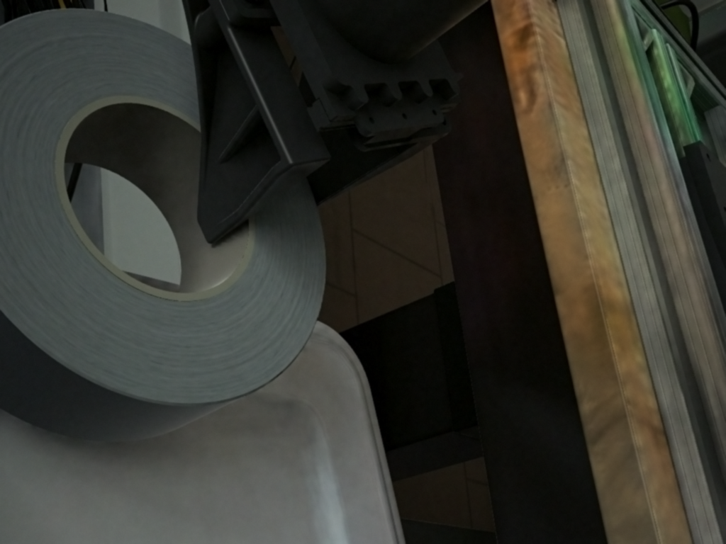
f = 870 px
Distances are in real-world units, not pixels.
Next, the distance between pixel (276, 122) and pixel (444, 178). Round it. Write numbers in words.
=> Twelve inches.
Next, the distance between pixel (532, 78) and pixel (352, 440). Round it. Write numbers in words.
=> Ten inches.
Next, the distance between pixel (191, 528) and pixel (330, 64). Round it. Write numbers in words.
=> Eight inches.
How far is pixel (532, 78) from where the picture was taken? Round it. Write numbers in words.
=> Twenty-one inches.
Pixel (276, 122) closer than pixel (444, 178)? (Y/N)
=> Y.
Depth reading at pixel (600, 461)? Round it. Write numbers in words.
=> Seventeen inches.
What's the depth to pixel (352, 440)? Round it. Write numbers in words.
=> Eighteen inches.
